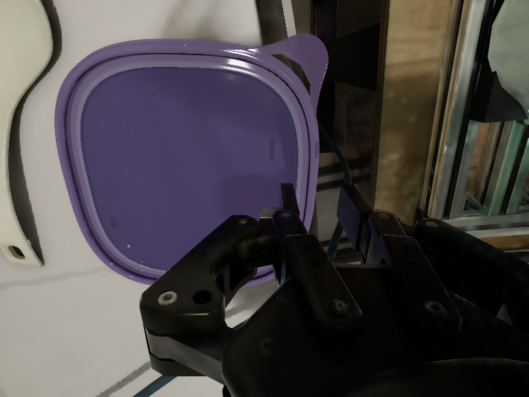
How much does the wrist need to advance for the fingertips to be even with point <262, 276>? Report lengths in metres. 0.019 metres
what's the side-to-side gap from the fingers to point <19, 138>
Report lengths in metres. left by 0.184 metres
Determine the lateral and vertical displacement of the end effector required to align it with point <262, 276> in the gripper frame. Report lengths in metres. left by 0.032 metres and down by 0.074 metres
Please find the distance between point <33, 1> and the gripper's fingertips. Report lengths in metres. 0.176 metres
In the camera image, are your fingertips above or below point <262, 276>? above
